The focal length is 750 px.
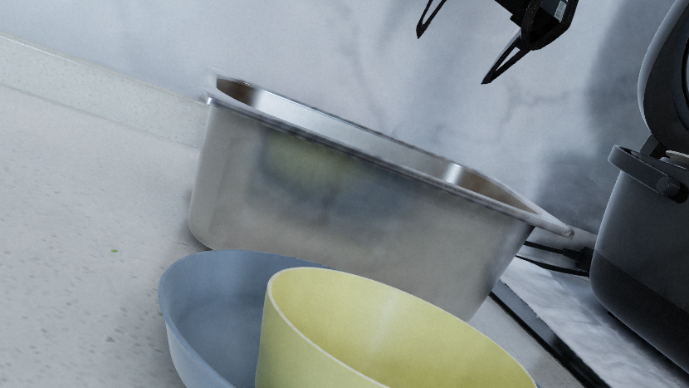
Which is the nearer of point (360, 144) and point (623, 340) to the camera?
point (360, 144)

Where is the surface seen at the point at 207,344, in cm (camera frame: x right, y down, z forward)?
(-6.2, 6.8, 33.7)

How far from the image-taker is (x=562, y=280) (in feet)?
2.70

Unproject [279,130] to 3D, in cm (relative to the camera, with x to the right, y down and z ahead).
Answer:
(-3.8, -3.7, 43.6)

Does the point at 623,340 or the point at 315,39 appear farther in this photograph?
the point at 315,39

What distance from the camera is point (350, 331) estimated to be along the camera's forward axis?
1.158 feet

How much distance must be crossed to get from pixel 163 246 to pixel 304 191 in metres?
0.09

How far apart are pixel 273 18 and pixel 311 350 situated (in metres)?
0.56

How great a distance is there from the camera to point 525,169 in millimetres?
889

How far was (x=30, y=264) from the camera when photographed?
36.3 centimetres

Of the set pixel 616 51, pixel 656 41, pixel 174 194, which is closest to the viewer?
pixel 174 194

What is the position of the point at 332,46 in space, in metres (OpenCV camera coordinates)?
(-0.013, -0.154, 0.784)

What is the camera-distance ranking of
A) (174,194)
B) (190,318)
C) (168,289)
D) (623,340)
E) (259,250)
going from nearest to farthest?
(168,289) < (190,318) < (259,250) < (174,194) < (623,340)

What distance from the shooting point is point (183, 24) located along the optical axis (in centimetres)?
73.9

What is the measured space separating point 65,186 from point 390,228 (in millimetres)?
215

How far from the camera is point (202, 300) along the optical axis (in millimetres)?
368

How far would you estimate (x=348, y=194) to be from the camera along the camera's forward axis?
468mm

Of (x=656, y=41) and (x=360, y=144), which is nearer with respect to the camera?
(x=360, y=144)

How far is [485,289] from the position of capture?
1.677 ft

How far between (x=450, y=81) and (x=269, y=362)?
1.978 ft

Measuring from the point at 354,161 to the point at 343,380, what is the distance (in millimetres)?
227

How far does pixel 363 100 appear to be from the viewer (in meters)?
0.81
